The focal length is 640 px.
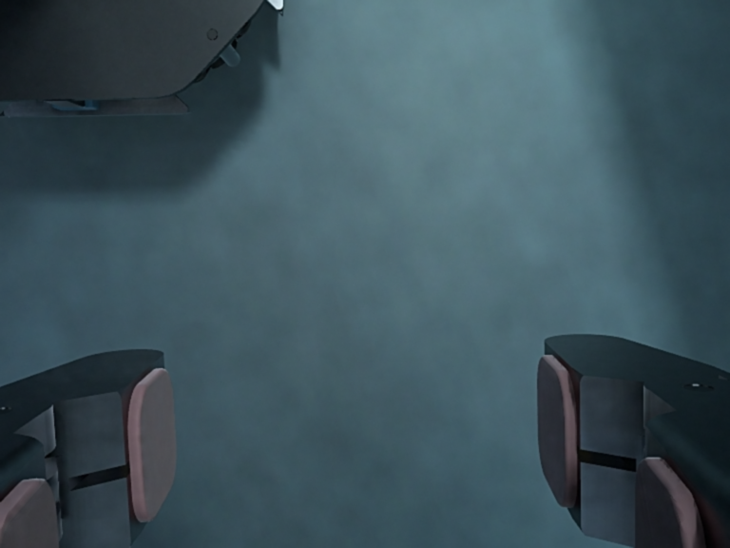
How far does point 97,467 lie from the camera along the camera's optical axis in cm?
12.6

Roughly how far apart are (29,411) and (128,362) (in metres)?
0.04

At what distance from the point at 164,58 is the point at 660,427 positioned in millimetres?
767

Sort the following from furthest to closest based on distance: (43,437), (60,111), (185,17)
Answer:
1. (60,111)
2. (185,17)
3. (43,437)

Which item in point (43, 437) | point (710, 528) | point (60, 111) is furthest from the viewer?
point (60, 111)

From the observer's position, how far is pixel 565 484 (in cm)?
13.2

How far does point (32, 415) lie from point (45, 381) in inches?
1.32

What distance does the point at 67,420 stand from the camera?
122 mm

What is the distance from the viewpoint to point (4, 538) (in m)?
0.07

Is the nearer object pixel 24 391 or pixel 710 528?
pixel 710 528

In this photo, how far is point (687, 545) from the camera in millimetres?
72

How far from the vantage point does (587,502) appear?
12.8cm

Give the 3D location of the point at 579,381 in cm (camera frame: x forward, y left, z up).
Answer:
(12.8, -4.3, -2.2)

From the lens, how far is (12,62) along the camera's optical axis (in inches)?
29.57

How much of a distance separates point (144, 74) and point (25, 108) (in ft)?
0.78

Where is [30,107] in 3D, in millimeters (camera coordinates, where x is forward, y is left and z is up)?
(873, 456, 228)

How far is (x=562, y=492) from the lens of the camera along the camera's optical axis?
13.4cm

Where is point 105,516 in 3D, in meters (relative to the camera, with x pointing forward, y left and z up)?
(0.127, 0.052, -0.048)

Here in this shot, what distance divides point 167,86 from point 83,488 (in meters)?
0.71

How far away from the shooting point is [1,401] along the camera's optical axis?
11.7 cm

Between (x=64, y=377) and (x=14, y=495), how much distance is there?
63 mm

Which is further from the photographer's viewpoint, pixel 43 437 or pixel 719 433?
pixel 43 437
